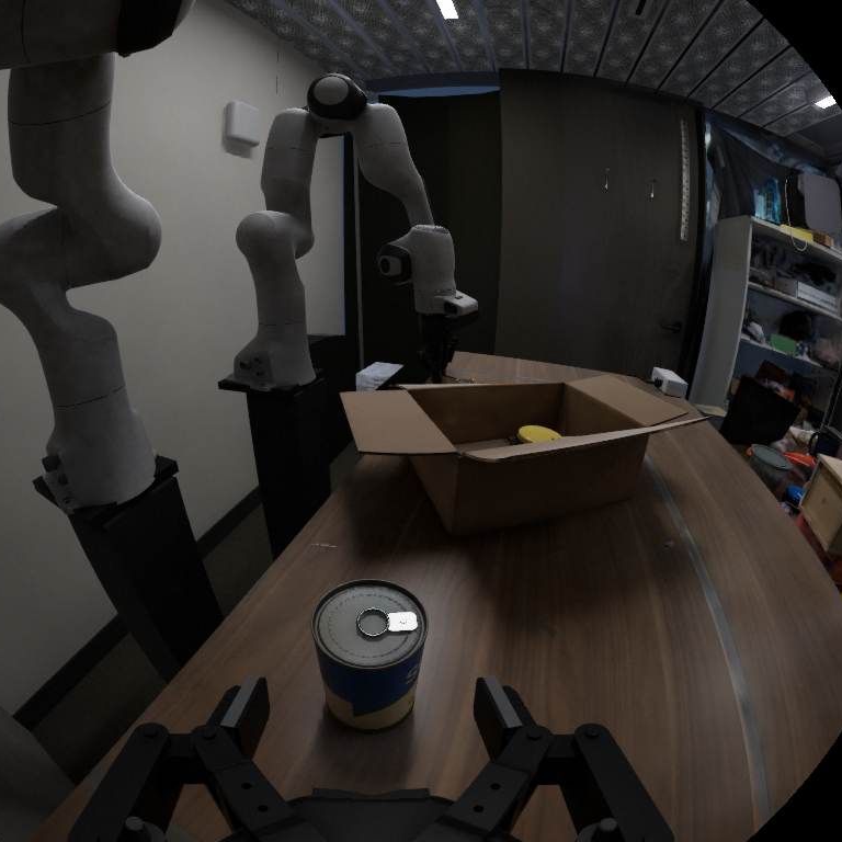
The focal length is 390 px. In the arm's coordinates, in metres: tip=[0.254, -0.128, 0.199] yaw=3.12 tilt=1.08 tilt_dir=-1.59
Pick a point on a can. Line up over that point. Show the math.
Can: at (367, 691)
Where the gripper would land: (371, 766)
Offset right in the image ≈ -0.003 m
Offset up in the image ≈ 0.027 m
Image right, in the arm's axes = (cos(yaw), sin(yaw)) = (cos(3.12), sin(3.12)) = (-1.000, 0.022)
Image up, in the arm's axes = (-sin(yaw), cos(yaw)) = (-0.022, -1.000)
Move = offset right * image right + offset up * image up = -0.003 * (-1.000, 0.022) + 0.027 * (-0.022, -1.000) = (0.002, -0.027) m
Target = tip + move = (0.254, -0.128) + (0.002, -0.027) = (0.256, -0.155) m
Length of the move = sqrt(0.002^2 + (-0.027)^2) = 0.027 m
Lined up before moving (within 0.02 m)? 0.027 >= 0.02, so no
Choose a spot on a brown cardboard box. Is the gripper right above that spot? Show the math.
Brown cardboard box: at (588, 470)
Where the gripper would land: (371, 766)
Offset right in the image ≈ 0.257 m
Offset up in the image ≈ 0.278 m
Image right, in the arm's axes = (cos(yaw), sin(yaw)) = (cos(3.12), sin(3.12)) = (-1.000, 0.022)
Image up, in the arm's axes = (-sin(yaw), cos(yaw)) = (-0.022, -1.000)
Move = offset right * image right + offset up * image up = 0.257 * (-1.000, 0.022) + 0.278 * (-0.022, -1.000) = (-0.263, -0.272) m
Target = tip + move = (0.254, -0.128) + (-0.263, -0.272) = (-0.009, -0.400) m
Length of the move = sqrt((-0.263)^2 + (-0.272)^2) = 0.378 m
Lined up (within 0.02 m)? 0.378 >= 0.02, so no
